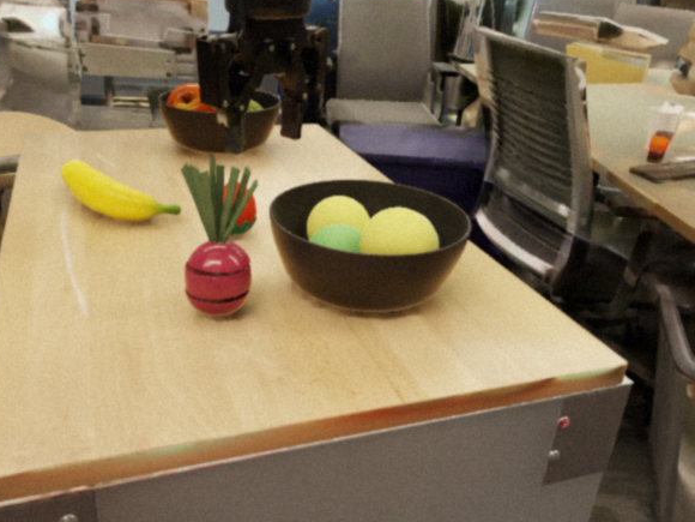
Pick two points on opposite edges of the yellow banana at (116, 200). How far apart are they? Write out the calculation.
Actual size ≈ 3.6 cm
Opposite edges: (109, 217), (123, 185)
Size in the image = √((123 − 109)² + (217 − 185)²) = 35 px
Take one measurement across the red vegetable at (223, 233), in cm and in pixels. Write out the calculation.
Actual size ≈ 8.0 cm
Opposite edges: (218, 164), (226, 272)
Size in the image = √((226 − 218)² + (272 − 164)²) = 108 px
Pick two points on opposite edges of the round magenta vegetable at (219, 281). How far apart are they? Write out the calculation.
Actual size ≈ 5.1 cm
Opposite edges: (184, 279), (251, 283)
Size in the image = √((251 − 184)² + (283 − 279)²) = 67 px
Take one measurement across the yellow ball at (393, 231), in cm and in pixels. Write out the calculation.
Actual size ≈ 5.3 cm
Opposite edges: (363, 231), (432, 231)
Size in the image = 432 − 363 = 69 px
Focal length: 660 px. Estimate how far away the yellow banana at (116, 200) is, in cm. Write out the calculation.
Distance = focal length × actual size / size in the image = 660 × 3.6 / 35 = 67.9 cm
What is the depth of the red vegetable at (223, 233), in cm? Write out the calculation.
Distance = focal length × actual size / size in the image = 660 × 8.0 / 108 = 48.9 cm
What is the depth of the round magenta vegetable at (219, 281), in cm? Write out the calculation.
Distance = focal length × actual size / size in the image = 660 × 5.1 / 67 = 50.2 cm
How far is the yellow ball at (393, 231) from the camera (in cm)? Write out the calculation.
Distance = focal length × actual size / size in the image = 660 × 5.3 / 69 = 50.7 cm
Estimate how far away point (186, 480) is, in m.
0.396
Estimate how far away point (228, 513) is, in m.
0.417
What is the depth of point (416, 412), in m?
0.434
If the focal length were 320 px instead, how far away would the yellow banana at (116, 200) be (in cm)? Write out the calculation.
Distance = focal length × actual size / size in the image = 320 × 3.6 / 35 = 32.9 cm
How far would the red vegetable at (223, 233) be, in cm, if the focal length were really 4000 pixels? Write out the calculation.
Distance = focal length × actual size / size in the image = 4000 × 8.0 / 108 = 296.3 cm
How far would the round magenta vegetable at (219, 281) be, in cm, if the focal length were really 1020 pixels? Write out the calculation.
Distance = focal length × actual size / size in the image = 1020 × 5.1 / 67 = 77.6 cm
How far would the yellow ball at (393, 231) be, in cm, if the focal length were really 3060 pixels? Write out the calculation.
Distance = focal length × actual size / size in the image = 3060 × 5.3 / 69 = 235.0 cm
